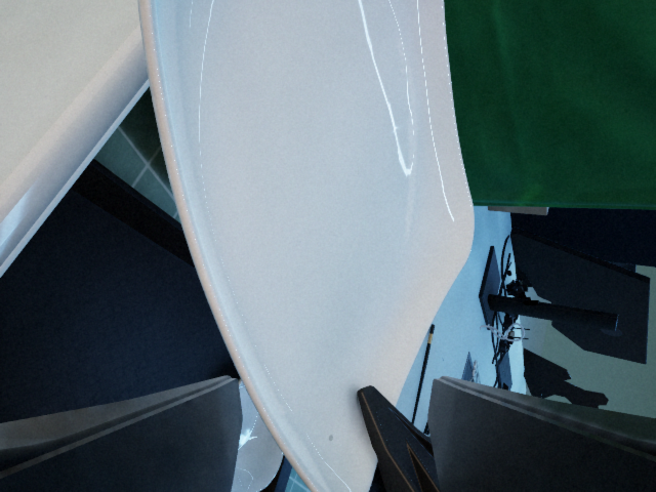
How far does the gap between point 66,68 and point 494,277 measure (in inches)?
60.55

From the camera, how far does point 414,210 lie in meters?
0.33

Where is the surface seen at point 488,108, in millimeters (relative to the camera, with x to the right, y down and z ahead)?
(195, -167, 659)

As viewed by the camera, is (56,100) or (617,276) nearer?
(56,100)

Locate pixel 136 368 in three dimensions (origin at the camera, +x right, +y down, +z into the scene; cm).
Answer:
(-14.5, 9.3, 41.1)

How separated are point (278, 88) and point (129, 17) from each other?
65 millimetres

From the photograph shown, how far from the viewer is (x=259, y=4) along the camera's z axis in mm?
181

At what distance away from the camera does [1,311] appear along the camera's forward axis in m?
0.31

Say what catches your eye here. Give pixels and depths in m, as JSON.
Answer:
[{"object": "monitor stand", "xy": [548, 312], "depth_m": 1.481}]

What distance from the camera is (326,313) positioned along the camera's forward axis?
234mm

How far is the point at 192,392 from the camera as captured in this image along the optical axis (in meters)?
0.07

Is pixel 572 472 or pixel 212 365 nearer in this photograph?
pixel 572 472

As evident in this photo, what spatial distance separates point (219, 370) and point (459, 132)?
0.43 m

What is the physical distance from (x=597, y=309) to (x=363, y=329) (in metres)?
1.65

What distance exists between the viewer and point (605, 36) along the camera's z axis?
21.15 inches

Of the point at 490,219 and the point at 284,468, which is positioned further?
the point at 490,219

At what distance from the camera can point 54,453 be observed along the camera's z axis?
0.122 feet

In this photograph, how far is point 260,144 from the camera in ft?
0.61
